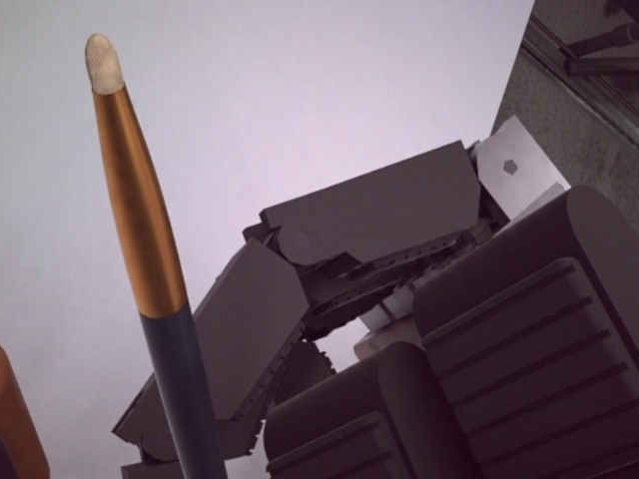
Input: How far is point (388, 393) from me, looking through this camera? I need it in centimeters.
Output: 10.0 centimeters
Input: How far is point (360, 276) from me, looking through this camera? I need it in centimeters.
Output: 20.9 centimeters
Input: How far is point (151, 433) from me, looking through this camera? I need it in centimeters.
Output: 17.4 centimeters
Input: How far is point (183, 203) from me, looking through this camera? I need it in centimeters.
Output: 41.8 centimeters
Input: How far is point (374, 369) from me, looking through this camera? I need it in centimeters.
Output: 10.2 centimeters
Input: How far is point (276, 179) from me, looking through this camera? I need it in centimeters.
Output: 45.1 centimeters
